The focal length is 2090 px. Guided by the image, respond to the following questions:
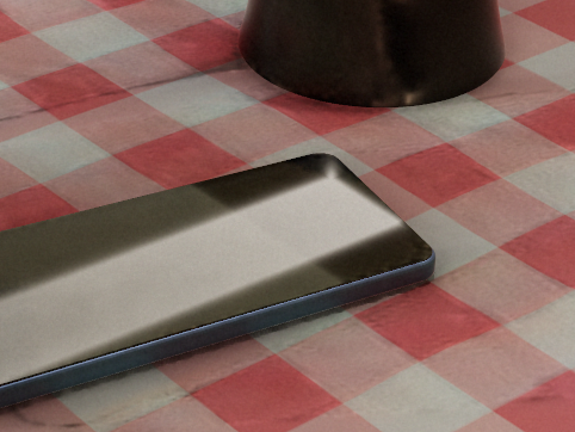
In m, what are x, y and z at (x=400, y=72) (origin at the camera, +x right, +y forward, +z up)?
(0.039, 0.718, 0.049)

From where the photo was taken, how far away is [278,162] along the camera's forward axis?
26.41 inches

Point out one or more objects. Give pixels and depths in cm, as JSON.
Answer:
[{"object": "black smartphone", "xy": [10, 331], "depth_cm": 58.6}]

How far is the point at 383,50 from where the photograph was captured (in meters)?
0.714

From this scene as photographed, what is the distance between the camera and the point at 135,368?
1.926 feet

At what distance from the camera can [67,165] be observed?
68.3cm

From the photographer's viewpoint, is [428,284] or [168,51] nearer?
[428,284]

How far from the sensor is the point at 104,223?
0.637 m

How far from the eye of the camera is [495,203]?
26.32 inches

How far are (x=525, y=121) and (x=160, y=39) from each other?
0.139 meters

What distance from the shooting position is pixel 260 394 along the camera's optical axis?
22.74 inches

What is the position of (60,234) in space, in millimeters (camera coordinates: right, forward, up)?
(-68, 631, -6)

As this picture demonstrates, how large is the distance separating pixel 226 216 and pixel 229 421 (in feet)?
0.307

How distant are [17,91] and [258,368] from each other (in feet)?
0.601

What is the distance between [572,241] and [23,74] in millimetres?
209

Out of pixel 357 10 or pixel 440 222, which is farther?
pixel 357 10

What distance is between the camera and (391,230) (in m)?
0.637

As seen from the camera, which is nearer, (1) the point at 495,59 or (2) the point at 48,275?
(2) the point at 48,275
